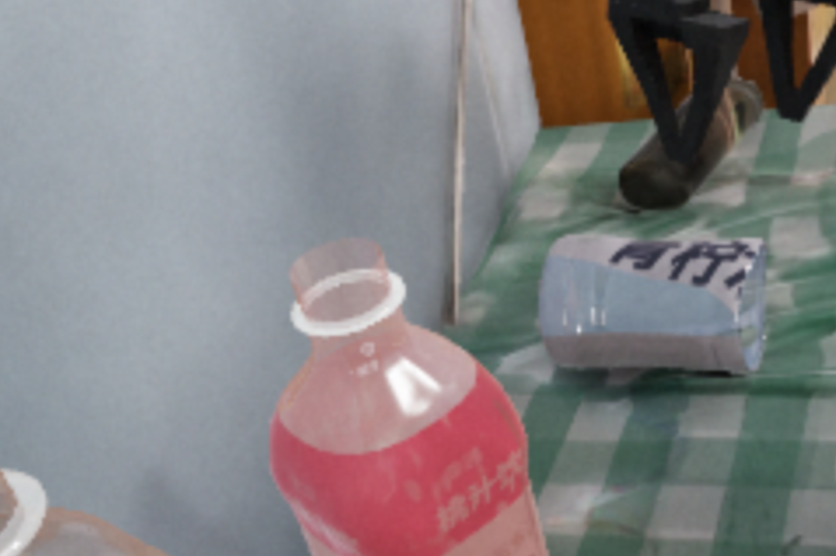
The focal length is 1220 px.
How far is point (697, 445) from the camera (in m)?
0.604
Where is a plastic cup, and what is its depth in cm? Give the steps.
Location: (666, 319)
Opposite edges: (650, 367), (653, 242)
Size in pixels = sqrt((653 - 650)**2 + (367 - 242)**2) = 125 px
Real size ~ 6.4 cm
Distance from the camera = focal length * real size / size in pixels = 1220 * 6.4 / 125 = 62.5 cm
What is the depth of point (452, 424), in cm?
40.5
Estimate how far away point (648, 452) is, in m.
0.608
